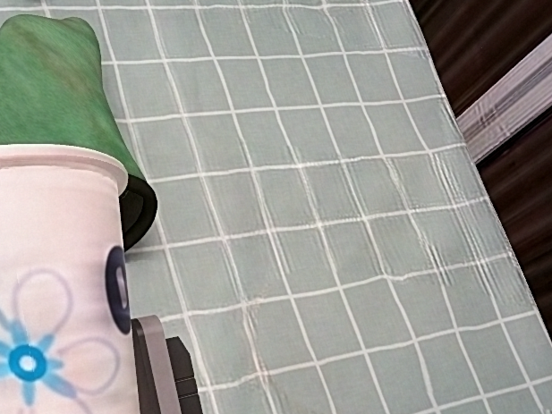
**Depth to the point at (415, 297), please.**
Roughly 53.7 centimetres

**Depth to the point at (171, 263), please.**
Roughly 47.2 centimetres

**Depth to the point at (259, 287), please.**
Roughly 48.9 centimetres

**Depth to the point at (304, 306), please.**
Roughly 49.8 centimetres

**Depth to the point at (81, 63), please.**
Roughly 43.5 centimetres

